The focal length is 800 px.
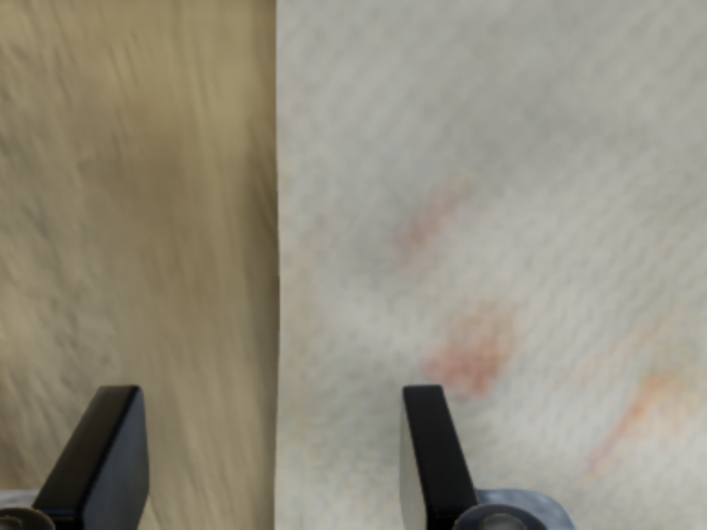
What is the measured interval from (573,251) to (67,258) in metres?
0.10

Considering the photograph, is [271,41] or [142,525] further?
[142,525]

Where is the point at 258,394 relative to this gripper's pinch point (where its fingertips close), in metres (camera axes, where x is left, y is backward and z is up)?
(0.006, -0.025, 0.002)

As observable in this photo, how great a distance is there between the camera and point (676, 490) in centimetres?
16.8

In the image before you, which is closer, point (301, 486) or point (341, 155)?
point (341, 155)

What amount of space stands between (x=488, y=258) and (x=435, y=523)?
0.215 ft

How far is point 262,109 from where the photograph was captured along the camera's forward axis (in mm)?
146

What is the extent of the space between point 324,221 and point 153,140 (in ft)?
0.12

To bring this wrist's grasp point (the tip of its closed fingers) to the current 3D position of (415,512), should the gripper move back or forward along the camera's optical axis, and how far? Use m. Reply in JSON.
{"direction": "back", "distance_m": 0.025}

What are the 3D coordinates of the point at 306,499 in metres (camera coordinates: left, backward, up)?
(0.010, -0.171, -0.050)

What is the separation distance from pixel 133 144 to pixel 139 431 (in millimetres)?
53

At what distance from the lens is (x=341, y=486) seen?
0.17 m

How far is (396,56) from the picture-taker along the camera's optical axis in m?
0.14

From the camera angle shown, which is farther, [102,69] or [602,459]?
[602,459]

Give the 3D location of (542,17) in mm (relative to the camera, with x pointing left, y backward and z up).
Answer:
(-33, -141, 43)

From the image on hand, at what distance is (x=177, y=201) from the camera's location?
0.15 metres

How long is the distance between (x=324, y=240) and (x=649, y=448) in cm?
7.9

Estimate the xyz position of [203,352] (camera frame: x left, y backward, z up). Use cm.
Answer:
(3.1, -16.1, -1.8)

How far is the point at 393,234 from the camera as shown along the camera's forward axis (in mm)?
153

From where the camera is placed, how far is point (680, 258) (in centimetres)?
15.7

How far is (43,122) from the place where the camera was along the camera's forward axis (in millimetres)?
145

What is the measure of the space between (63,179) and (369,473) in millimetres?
86

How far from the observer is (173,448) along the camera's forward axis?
0.550 ft

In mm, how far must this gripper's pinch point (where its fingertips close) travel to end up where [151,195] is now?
50

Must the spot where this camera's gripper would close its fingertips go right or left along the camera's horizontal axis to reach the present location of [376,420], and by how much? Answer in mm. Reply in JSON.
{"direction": "right", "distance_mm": 19}
